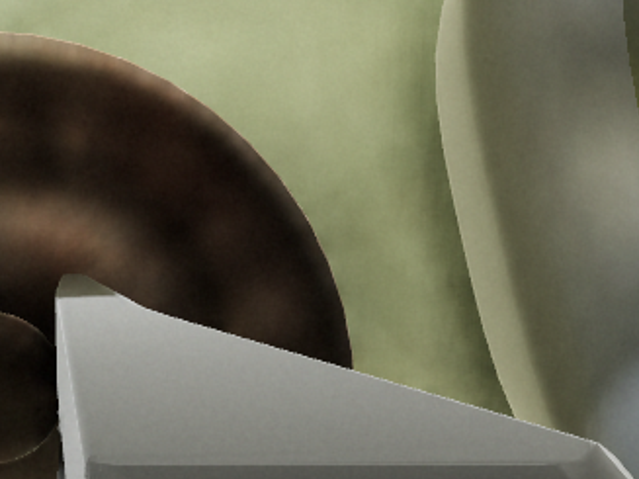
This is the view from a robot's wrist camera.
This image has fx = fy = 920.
**From where the camera sits, does the spot at pixel [251, 417] lie nearer than the spot at pixel [10, 96]?**
yes

**distance from camera to the spot at pixel [253, 141] (inches)? Just the number.**
6.0

**Please report the distance between the lens and the spot at pixel [303, 261]. (Unit: inches) Just the number.**
3.8

**Which would the camera see as farther away: the spot at pixel [628, 288] or the spot at pixel [272, 2]?**
spot at pixel [272, 2]

**Work out how far the spot at pixel [299, 145] is from the spot at pixel [10, 96]. (Unit: inches) Just the number.**
2.6

**What's the distance from my viewpoint to the spot at pixel [299, 145] (inches)? Just the number.**
6.1

**Next, the distance between the spot at pixel [251, 417] and the spot at pixel [272, 2]. (Unit: inches) Just the number.**
5.0

